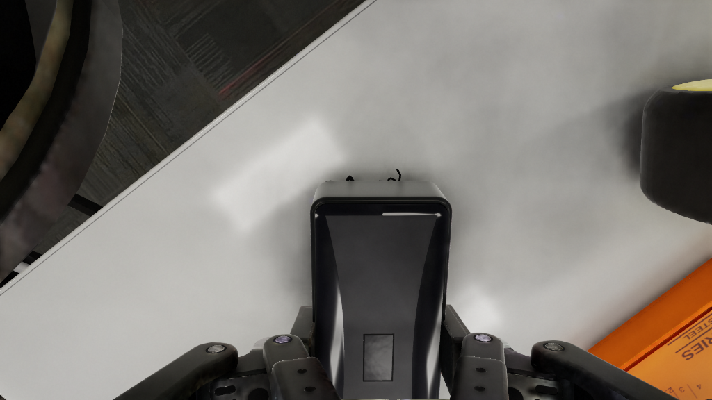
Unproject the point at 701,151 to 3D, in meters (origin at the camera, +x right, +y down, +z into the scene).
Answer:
(0.098, -0.014, 0.119)

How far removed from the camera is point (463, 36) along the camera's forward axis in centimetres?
15.3

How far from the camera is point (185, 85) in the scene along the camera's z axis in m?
1.19

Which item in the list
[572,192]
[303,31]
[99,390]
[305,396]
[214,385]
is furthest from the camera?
[303,31]

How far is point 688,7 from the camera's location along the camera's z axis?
0.493ft

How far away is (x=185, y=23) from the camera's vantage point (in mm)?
1140

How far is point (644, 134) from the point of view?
5.74 inches

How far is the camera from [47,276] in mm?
179

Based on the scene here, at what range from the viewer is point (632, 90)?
158 mm

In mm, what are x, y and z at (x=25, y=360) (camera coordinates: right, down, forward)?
(-150, 73, 191)

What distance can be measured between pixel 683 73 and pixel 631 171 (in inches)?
1.55

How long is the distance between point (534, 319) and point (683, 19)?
5.06 inches

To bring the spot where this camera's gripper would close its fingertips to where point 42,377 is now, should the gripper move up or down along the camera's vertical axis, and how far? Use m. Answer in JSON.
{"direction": "down", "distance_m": 0.029}

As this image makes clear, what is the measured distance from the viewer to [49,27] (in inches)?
0.57

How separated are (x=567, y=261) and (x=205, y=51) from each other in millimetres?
1187

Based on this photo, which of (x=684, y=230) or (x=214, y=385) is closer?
(x=214, y=385)

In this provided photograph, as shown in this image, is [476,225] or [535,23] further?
[476,225]

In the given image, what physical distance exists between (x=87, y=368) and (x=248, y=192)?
0.12m

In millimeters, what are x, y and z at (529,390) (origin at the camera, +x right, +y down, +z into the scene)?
(49, 54, 118)

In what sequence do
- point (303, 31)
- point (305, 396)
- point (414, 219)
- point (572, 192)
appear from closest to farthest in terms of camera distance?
1. point (305, 396)
2. point (414, 219)
3. point (572, 192)
4. point (303, 31)

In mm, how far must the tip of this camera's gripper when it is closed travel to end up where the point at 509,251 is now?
64

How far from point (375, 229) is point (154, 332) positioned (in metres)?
0.12

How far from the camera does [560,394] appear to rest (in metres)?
0.12

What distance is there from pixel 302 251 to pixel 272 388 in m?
0.08

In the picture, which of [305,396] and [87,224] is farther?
[87,224]

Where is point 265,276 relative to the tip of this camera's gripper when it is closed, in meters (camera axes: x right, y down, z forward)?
(-0.046, -0.020, 0.004)

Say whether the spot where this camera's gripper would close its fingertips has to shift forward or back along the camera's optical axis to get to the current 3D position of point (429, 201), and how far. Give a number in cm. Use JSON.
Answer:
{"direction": "back", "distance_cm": 3.6}
